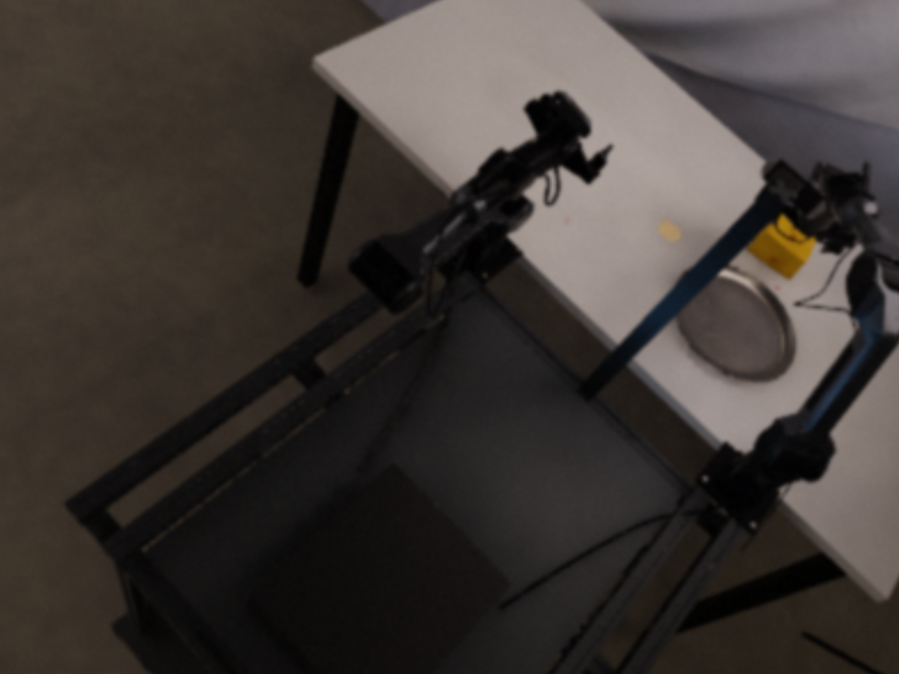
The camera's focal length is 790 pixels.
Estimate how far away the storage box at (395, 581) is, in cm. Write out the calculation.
Actual span ≈ 26.5 cm
Opposite edges: (303, 671), (454, 525)
Span in the image = √((454 − 303)² + (671 − 525)²) = 210 px
Distance from the camera = focal length × actual span ÷ span in the image = 790 × 26.5 ÷ 210 = 99.7 cm
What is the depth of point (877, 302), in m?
1.074
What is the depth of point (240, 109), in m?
2.365
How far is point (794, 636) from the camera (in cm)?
208.6
